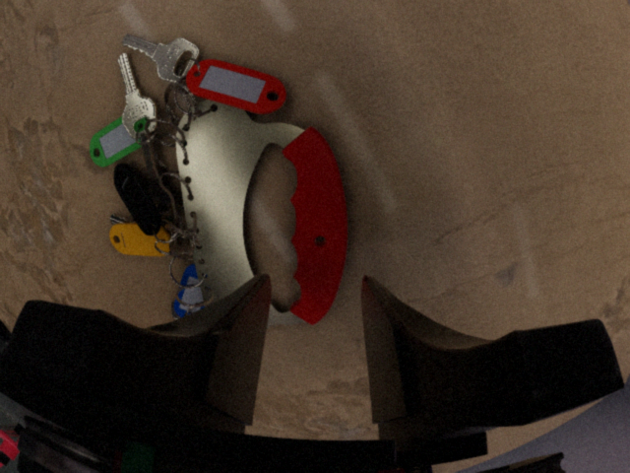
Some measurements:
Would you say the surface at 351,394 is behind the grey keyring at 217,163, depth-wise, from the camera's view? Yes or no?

yes

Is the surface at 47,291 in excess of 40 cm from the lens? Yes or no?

no

